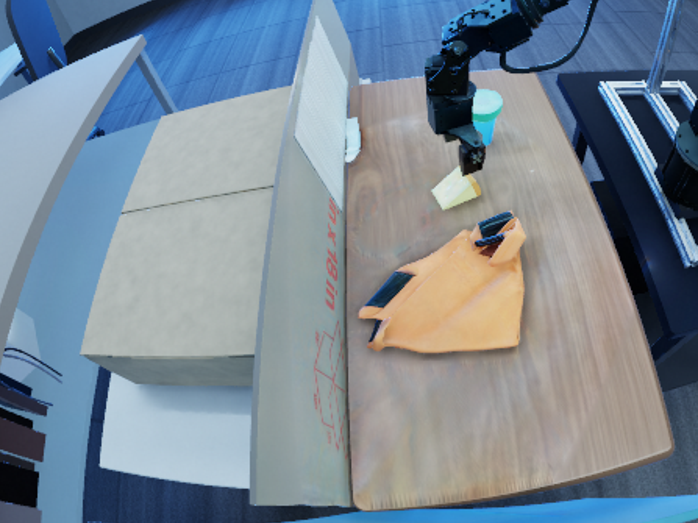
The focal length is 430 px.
Q1. Which is nearer to us in this shot, the yellow cheese wedge seen at (448, 189) or the long thin upright panel seen at (299, 336)? Reply in plain English.
A1. Looks like the long thin upright panel.

Q2. Estimate the camera's range to the orange bag seen at (475, 302). Answer in cm. No need to be exact. Reply in plain English.
A2. Estimated at 46 cm.

Q3. Camera distance of the spot at (498, 384) in cm? No need to be exact. Reply in plain English.
A3. Somewhere near 42 cm.

